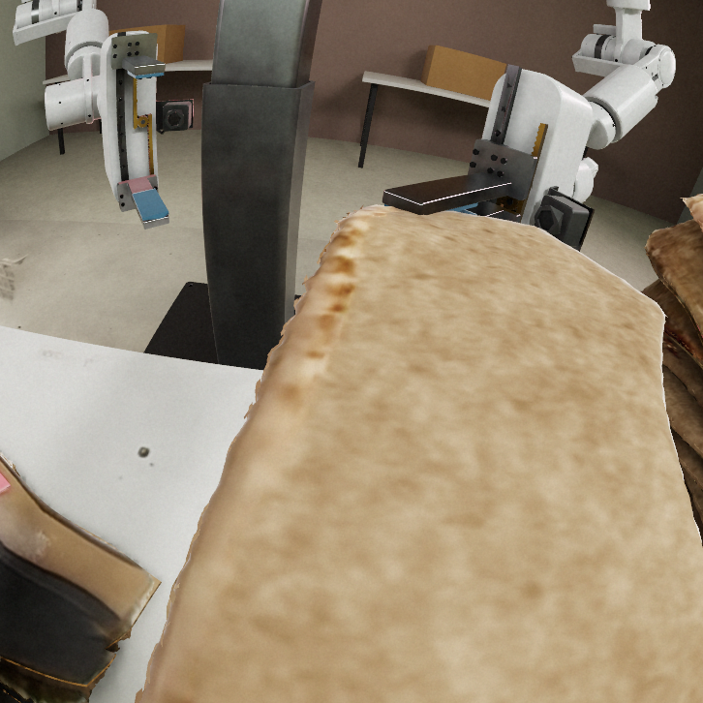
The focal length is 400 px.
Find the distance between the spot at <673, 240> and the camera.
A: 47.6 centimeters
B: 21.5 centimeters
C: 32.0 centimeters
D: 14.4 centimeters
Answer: B
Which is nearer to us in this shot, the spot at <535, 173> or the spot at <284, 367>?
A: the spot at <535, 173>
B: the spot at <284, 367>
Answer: B
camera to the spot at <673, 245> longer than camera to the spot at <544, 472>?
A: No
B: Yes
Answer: B
